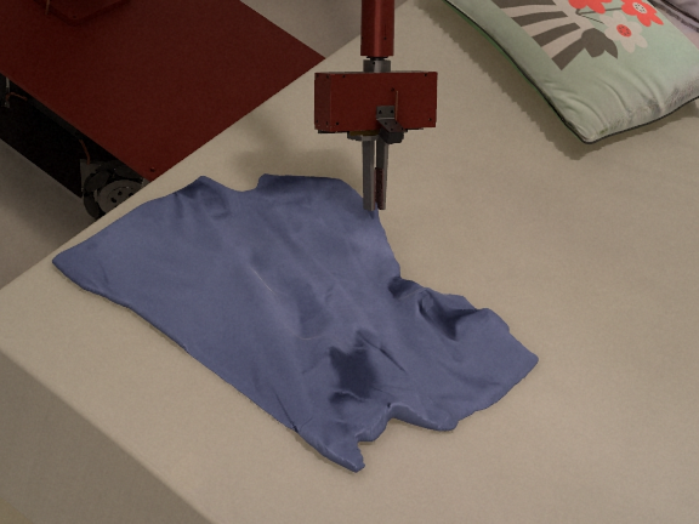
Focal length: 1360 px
Query: Which is the more distant of the surface at (x=81, y=77) and the surface at (x=403, y=303)?
Result: surface at (x=81, y=77)
Query: What's the straight distance from the surface at (x=267, y=91) over to the surface at (x=81, y=77) (metres)?
Result: 0.34
Query: Give the depth of the surface at (x=72, y=114) relative to the camera. In metres, please.
Result: 2.25
Query: How far is the surface at (x=403, y=303) located from the surface at (x=72, y=114) (metres)?
Result: 0.80
